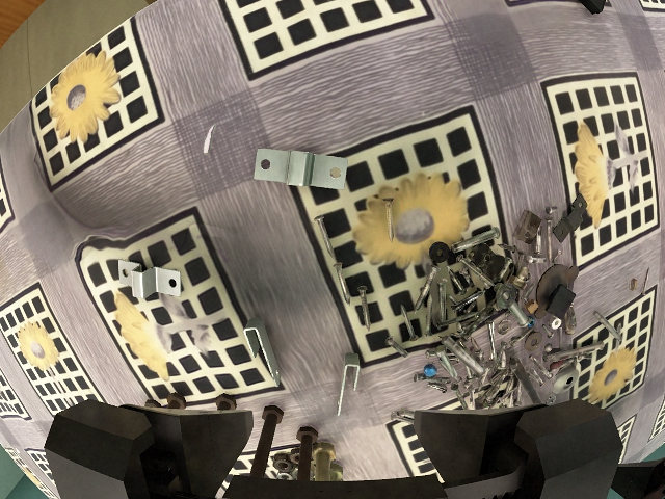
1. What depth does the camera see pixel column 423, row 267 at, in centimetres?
17.8 centimeters
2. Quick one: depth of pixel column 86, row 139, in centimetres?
15.7 centimeters
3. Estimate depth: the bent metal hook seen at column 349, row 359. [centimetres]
18.4 centimeters
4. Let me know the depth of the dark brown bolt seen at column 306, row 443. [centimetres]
19.5 centimeters
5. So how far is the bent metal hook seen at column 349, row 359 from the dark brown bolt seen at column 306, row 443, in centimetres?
7.7 centimeters
